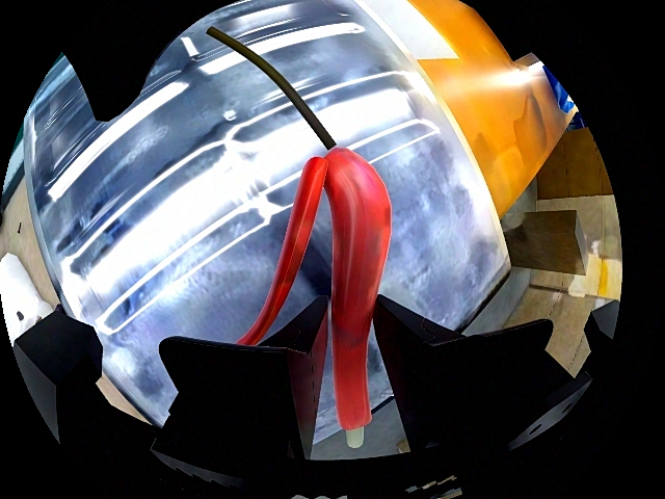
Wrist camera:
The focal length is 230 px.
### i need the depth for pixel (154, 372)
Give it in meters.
0.10 m

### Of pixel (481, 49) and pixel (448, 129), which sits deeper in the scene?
pixel (481, 49)

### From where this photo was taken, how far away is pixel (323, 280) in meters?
0.13 m

